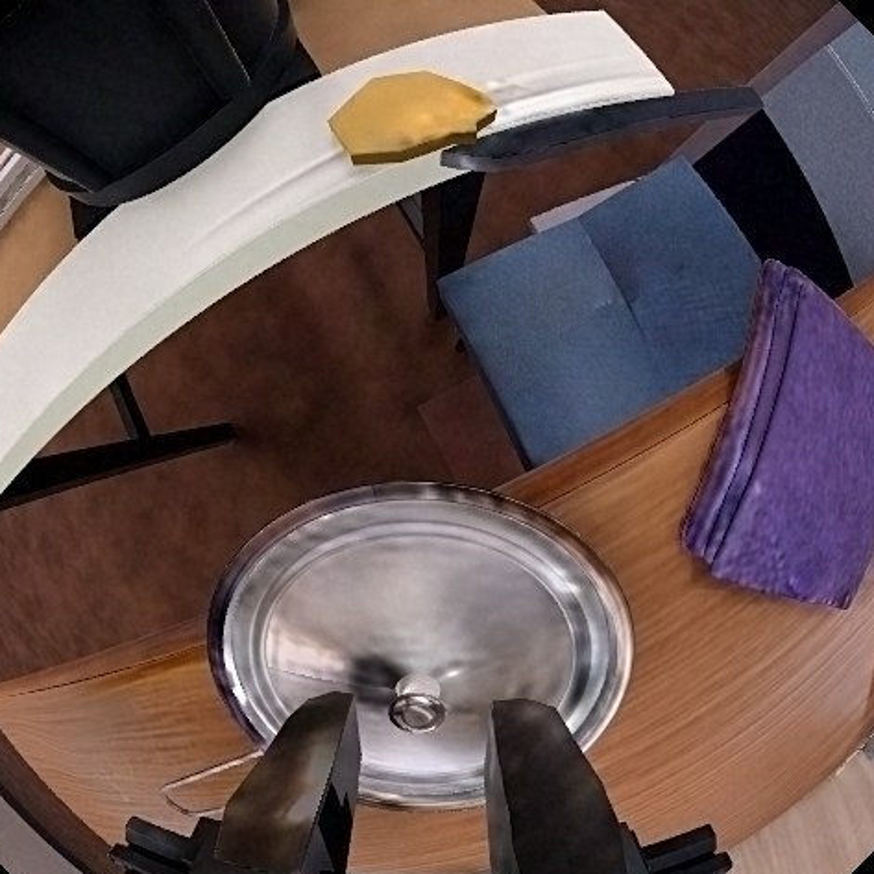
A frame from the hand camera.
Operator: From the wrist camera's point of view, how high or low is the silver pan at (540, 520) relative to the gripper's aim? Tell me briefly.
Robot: Shift 47mm up to line up.
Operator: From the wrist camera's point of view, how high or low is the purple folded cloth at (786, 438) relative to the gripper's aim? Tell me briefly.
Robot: Shift 62mm up to line up.
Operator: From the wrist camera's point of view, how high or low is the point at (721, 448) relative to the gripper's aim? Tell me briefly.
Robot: Shift 58mm up to line up.
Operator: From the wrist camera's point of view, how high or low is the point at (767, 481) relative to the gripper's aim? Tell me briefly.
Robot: Shift 49mm up to line up.
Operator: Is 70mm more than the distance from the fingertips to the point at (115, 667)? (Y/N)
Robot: N
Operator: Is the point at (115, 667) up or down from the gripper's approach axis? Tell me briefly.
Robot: The gripper should go down.
